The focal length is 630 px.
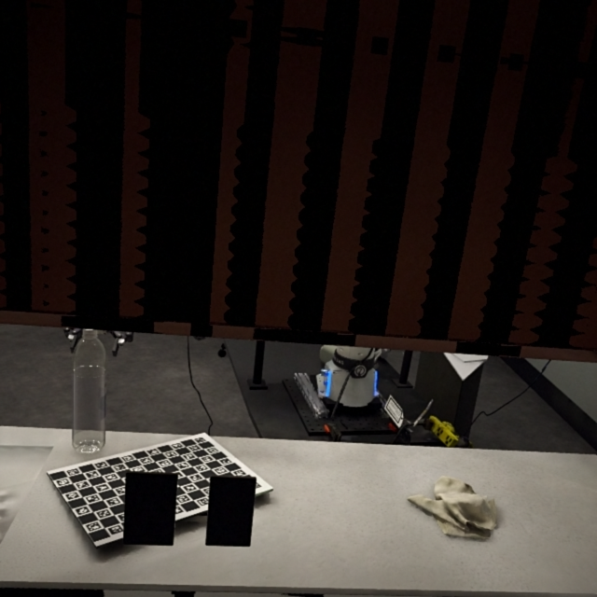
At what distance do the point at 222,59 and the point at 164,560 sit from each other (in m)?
0.853

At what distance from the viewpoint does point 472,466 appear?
1535 mm

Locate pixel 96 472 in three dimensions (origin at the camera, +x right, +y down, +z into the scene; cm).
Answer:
(-42.8, 36.9, 133.2)

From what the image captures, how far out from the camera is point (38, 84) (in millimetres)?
706

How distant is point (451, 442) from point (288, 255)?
111.6cm

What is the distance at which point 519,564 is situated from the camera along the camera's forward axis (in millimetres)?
1203

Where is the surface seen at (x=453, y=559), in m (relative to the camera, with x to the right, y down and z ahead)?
(0.296, 0.497, 1.198)

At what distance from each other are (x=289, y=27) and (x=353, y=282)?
312 millimetres

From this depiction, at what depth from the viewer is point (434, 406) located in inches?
107.82

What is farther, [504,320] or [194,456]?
[194,456]

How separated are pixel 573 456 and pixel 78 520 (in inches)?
48.00

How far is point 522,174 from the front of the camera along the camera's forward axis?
776 millimetres

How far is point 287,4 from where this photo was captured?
0.704 metres

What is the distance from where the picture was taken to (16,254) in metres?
0.751

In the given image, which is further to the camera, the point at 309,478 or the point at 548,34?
the point at 309,478

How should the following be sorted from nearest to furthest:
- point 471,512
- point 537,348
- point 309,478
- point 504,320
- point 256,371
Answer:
point 504,320 → point 537,348 → point 471,512 → point 309,478 → point 256,371

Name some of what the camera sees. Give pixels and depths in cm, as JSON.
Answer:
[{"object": "cream cloth", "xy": [474, 517], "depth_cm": 131.6}, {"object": "water bottle", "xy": [91, 386], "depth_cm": 136.1}]

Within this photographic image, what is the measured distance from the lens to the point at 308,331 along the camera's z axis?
2.664 ft
